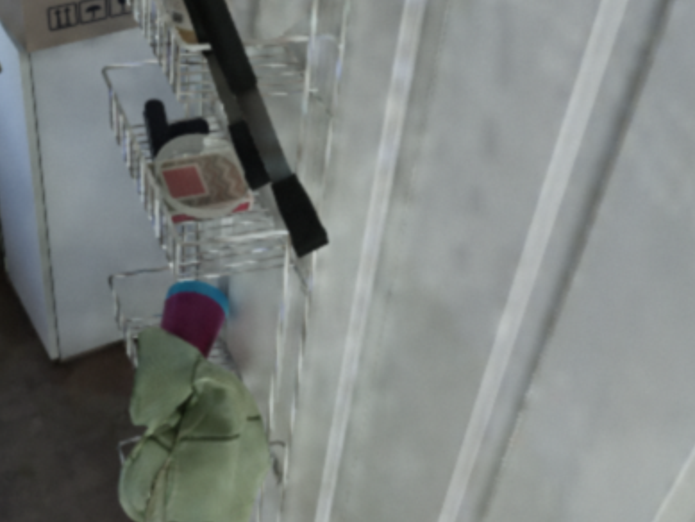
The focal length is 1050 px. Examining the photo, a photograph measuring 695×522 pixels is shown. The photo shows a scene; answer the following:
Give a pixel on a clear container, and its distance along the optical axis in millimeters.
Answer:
(179, 147), 1013 millimeters

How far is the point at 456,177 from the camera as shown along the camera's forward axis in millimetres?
663

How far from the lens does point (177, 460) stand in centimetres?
106.7

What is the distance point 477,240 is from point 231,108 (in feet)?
0.845

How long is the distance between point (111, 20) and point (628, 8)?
4.464ft

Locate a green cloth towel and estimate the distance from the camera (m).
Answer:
(211,483), 1.048 m

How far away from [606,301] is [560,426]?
0.327 ft

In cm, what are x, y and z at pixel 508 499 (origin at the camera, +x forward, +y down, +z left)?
(67.9, 15.3, -10.3)

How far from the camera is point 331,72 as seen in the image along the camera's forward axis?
811 mm

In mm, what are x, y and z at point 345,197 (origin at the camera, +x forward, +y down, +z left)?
(835, -51, 1)

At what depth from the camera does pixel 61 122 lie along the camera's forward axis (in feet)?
5.991

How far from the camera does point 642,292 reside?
1.662 ft

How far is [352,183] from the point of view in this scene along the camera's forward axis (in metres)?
0.815

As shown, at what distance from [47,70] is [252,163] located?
3.322 feet

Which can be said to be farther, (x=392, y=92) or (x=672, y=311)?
(x=392, y=92)

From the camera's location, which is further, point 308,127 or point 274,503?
point 274,503

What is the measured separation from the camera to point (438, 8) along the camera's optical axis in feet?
2.140

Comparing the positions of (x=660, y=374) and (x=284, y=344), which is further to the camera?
(x=284, y=344)

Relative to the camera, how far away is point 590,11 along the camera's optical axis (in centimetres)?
50.4
